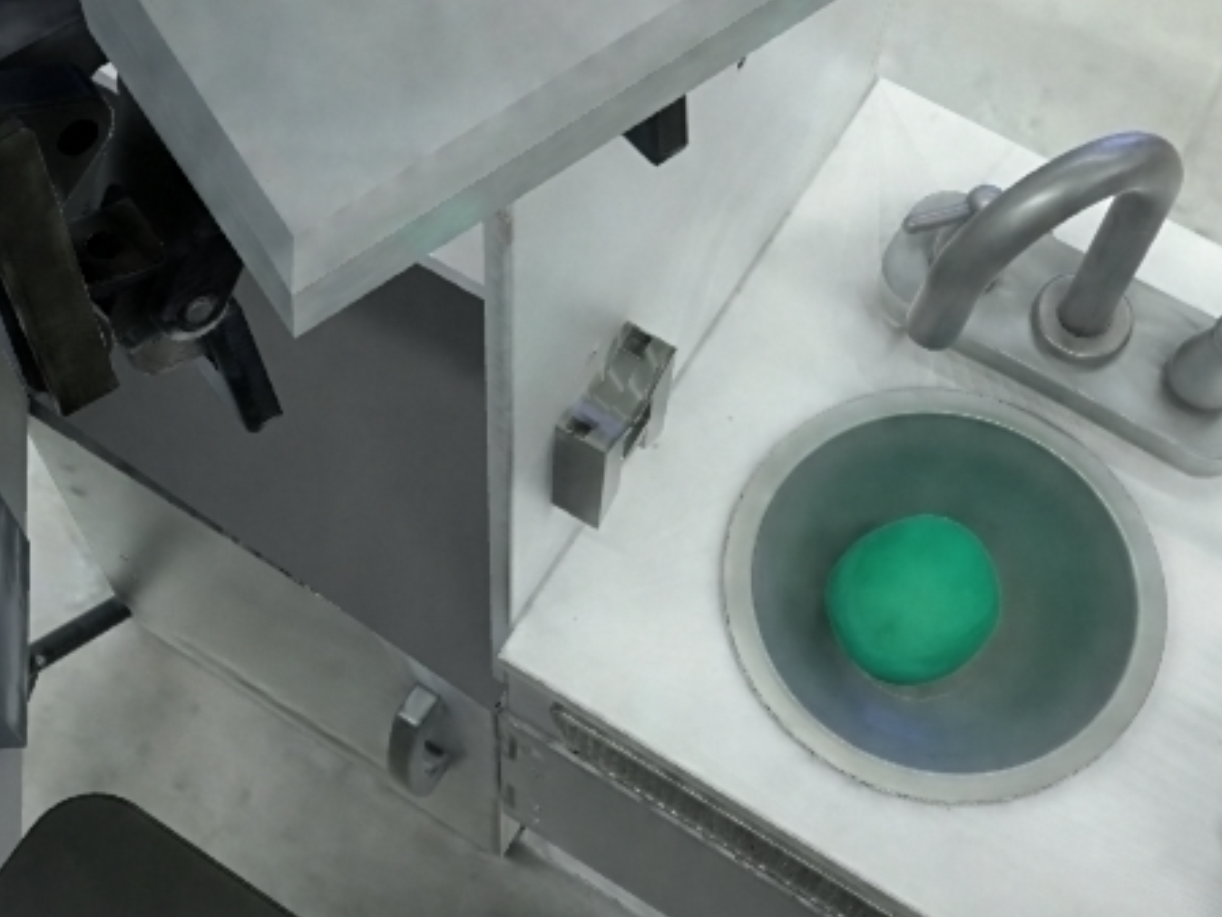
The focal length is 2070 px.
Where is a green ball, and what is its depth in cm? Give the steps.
Position in the image: (910, 619)
Edges: (837, 639), (993, 561)
Apparent span = √((993 − 837)² + (639 − 561)²) = 174 px
Physical span ≈ 6.7 cm
Depth = focal length × physical span ÷ apparent span = 2070 × 6.7 ÷ 174 = 79.7 cm
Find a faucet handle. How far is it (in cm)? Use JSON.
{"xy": [1193, 382], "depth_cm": 77.2}
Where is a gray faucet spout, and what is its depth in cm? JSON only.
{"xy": [994, 235], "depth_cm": 67.0}
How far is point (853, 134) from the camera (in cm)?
86.4
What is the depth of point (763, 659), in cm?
76.8
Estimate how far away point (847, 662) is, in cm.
83.1
